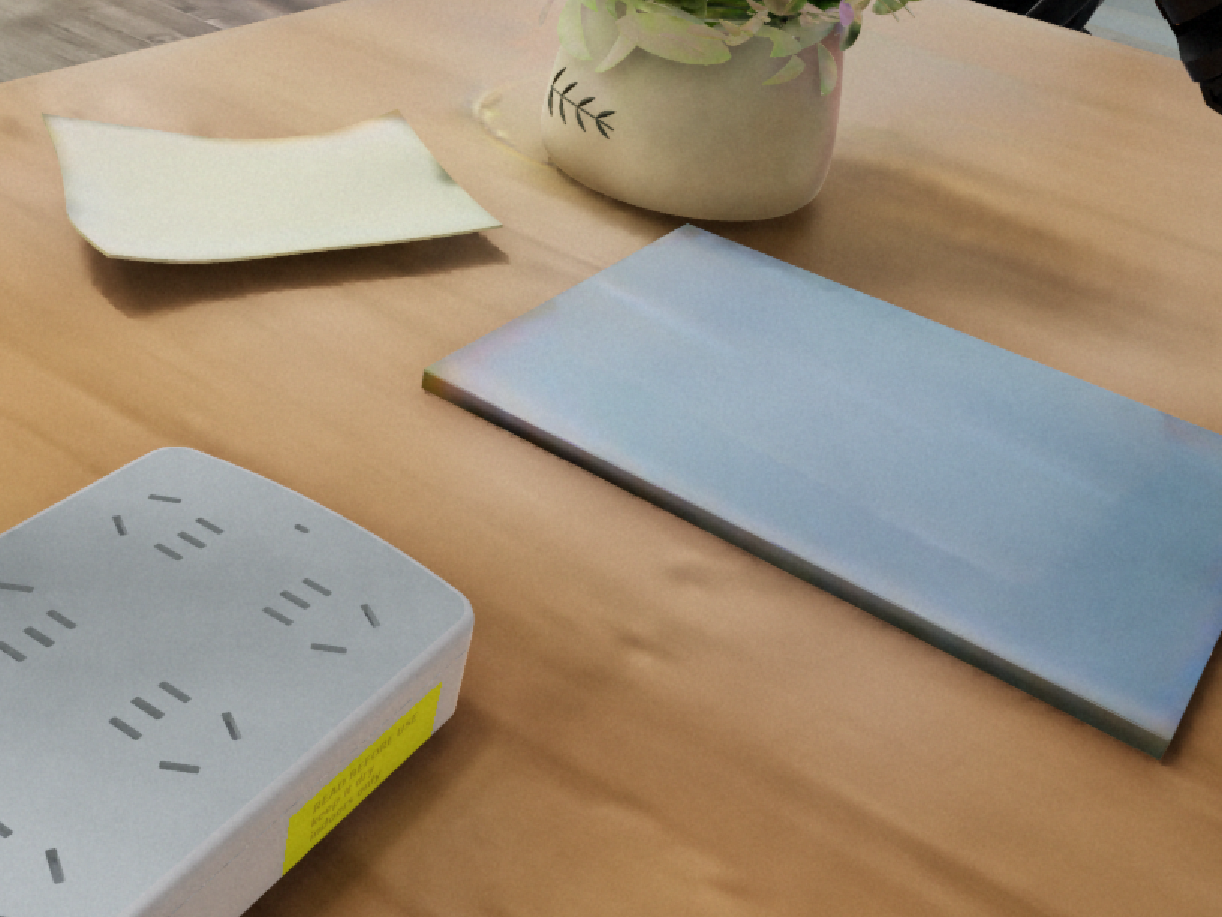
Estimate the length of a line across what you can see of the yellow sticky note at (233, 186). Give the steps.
Actual size: about 14.3 cm
Edge pixels: (64, 188), (458, 185)
Size in the image = sqrt((458 - 64)^2 + (188 - 185)^2) = 394 px
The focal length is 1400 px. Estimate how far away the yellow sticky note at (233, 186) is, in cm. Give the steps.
Depth = focal length * actual size / size in the image = 1400 * 14.3 / 394 = 50.8 cm
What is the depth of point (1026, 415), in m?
0.447
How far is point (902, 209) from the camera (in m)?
0.600
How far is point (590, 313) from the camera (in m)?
0.467
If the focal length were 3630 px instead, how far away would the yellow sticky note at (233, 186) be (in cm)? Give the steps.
Depth = focal length * actual size / size in the image = 3630 * 14.3 / 394 = 131.7 cm
